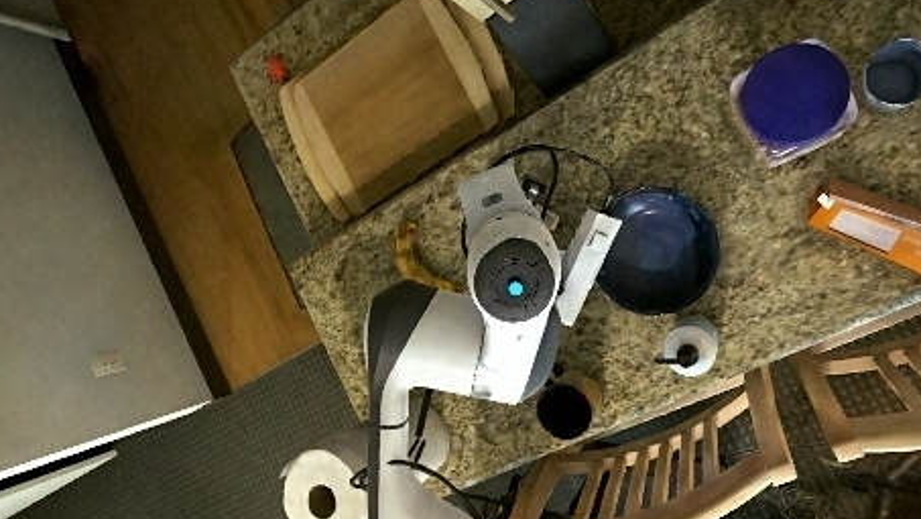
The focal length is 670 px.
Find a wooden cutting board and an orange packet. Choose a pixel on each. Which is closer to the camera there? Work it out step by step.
Wooden cutting board: pixel (413, 88), depth ≈ 121.9 cm
Orange packet: pixel (887, 226), depth ≈ 85.8 cm
Comparison: 85.8 < 121.9
Answer: orange packet
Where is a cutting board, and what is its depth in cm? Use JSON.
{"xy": [340, 212], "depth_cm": 131.7}
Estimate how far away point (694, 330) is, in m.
0.880
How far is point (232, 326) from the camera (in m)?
2.560
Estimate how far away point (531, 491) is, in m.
1.214
